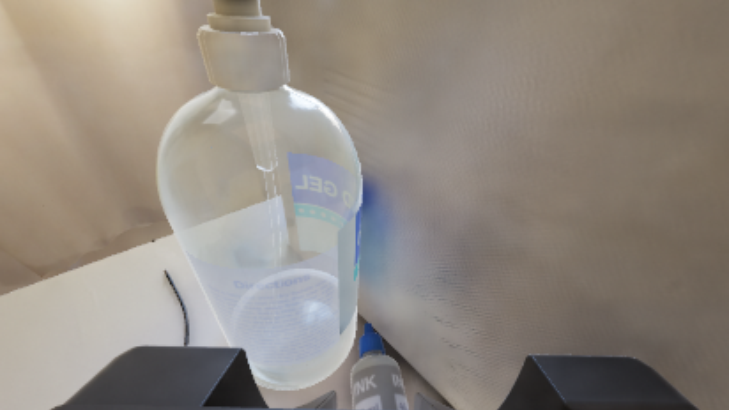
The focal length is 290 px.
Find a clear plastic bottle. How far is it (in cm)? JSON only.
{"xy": [262, 181], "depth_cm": 10.9}
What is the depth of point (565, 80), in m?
0.086
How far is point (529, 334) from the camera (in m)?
0.134
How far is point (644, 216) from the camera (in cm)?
8.5
